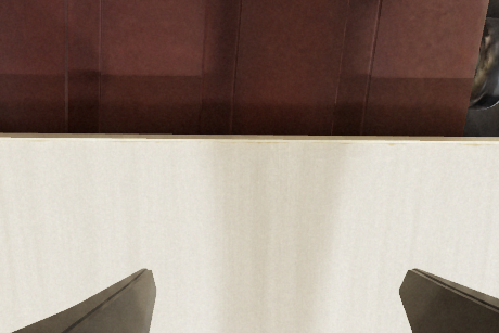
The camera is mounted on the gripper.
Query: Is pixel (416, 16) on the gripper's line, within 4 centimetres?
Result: no
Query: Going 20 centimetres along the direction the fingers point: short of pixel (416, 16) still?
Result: no
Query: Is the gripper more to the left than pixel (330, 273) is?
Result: yes
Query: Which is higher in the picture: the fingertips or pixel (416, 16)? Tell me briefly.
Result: Pixel (416, 16) is higher in the picture.
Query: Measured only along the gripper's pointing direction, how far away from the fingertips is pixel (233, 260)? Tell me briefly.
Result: 5.1 centimetres.
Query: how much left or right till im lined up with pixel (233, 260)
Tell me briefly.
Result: Maybe 1.5 centimetres left.
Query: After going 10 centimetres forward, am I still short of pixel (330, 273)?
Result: no
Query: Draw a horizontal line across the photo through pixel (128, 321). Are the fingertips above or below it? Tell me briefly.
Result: In the photo, the fingertips are above pixel (128, 321).
